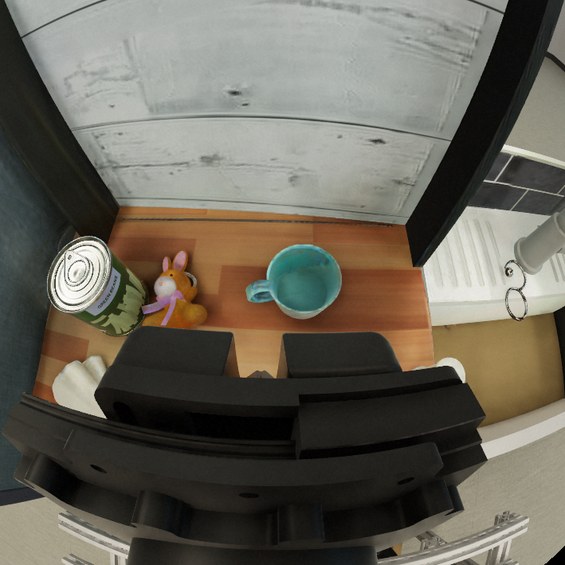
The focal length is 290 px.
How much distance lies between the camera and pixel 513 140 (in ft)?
3.72

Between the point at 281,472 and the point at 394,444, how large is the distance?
0.053 ft

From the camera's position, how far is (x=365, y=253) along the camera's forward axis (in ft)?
0.91

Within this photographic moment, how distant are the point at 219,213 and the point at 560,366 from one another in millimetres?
565

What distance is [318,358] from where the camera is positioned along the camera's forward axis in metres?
0.05

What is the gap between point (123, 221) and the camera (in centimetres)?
29.4

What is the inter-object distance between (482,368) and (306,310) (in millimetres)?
278

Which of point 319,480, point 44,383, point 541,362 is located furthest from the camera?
point 541,362

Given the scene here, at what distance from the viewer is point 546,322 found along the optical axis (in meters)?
0.34

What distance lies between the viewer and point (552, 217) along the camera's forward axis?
0.697 feet

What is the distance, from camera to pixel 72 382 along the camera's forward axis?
8.58 inches

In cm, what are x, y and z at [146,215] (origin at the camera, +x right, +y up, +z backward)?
(-15.4, 7.3, -29.7)

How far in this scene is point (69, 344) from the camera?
0.24 metres

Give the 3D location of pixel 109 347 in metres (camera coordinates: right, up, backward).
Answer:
(-0.162, -0.066, -0.240)

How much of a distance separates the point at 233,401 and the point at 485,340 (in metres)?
0.42

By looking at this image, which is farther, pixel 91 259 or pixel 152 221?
pixel 152 221

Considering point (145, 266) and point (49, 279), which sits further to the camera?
point (145, 266)
